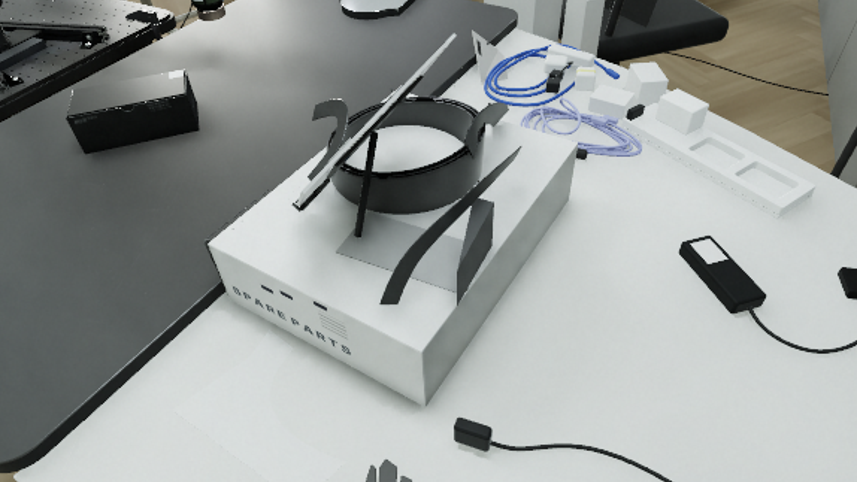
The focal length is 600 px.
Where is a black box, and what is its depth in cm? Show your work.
Pixel: (117, 126)
Endpoints: (79, 144), (195, 99)
Size in pixels = sqrt((195 - 79)^2 + (144 - 99)^2) = 124 px
Real size: about 21.1 cm
Distance from the camera = focal length * real size / size in pixels = 600 * 21.1 / 124 = 102.1 cm
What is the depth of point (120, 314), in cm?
78.4
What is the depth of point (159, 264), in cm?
84.7
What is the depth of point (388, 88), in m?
1.168
